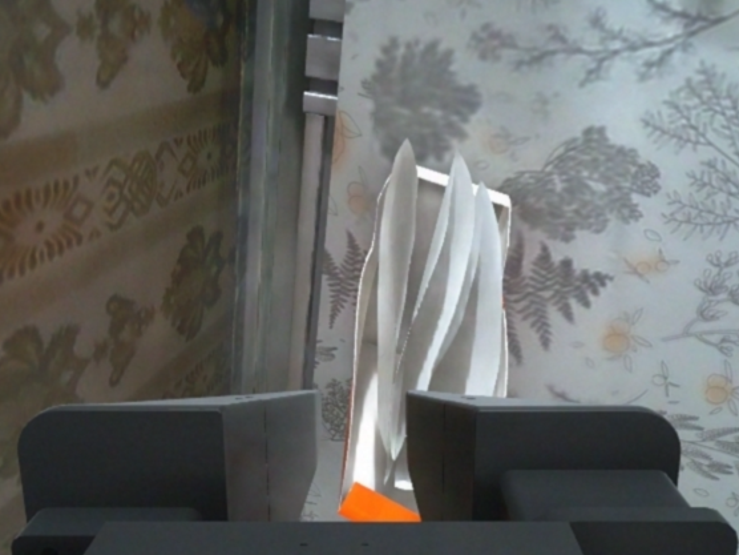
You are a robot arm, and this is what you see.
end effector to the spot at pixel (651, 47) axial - 7 inches.
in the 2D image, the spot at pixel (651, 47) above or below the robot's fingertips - Above.
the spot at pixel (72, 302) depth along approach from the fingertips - 5 inches.
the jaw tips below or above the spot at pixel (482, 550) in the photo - Above.
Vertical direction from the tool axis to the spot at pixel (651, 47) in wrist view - Up.
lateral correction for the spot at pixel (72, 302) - Left.
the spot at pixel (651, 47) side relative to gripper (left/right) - Right.
